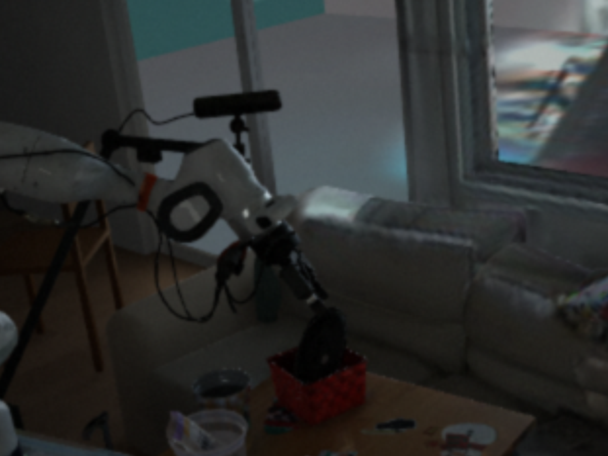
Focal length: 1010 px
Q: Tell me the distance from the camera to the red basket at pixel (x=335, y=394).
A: 1.73 metres, roughly.
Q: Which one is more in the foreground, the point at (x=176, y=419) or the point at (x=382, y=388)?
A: The point at (x=176, y=419) is nearer the lens.
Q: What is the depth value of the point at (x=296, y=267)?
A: The depth is 1.68 metres.
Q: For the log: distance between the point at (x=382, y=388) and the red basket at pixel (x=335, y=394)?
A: 0.13 metres or so.
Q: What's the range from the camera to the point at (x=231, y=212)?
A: About 1.69 metres.
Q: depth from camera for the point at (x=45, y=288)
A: It's 2.28 metres away.
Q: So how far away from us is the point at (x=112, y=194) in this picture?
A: Its depth is about 1.78 metres.
